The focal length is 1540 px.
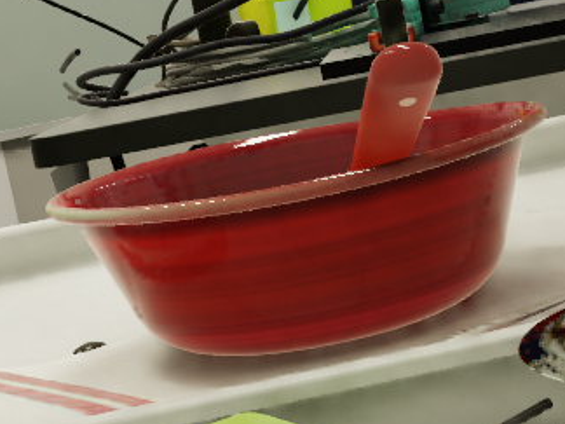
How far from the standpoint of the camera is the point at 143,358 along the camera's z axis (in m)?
0.507

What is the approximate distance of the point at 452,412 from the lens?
0.359m

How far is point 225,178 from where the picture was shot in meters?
0.573

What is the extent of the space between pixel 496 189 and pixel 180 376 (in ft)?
0.367

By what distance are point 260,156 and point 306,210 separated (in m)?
0.147

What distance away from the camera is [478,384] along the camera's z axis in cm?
35.6

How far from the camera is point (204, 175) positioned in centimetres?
57.0

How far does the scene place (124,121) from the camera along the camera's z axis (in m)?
0.907

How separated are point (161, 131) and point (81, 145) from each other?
0.048 metres

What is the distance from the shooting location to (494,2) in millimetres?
1144

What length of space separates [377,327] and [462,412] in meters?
0.102

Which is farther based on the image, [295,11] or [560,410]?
[295,11]

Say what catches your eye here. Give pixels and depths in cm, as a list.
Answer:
- red handled spoon [391,136]: 41.7 cm
- thick cable [147,54]: 115.8 cm
- red bowl [260,203]: 42.5 cm

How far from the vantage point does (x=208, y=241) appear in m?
0.442

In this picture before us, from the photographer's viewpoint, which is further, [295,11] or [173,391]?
[295,11]

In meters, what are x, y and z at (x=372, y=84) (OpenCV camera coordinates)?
(0.023, -0.033, 0.393)

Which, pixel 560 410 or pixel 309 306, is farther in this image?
pixel 309 306

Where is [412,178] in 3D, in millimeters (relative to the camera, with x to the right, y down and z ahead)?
(37, -9, 439)
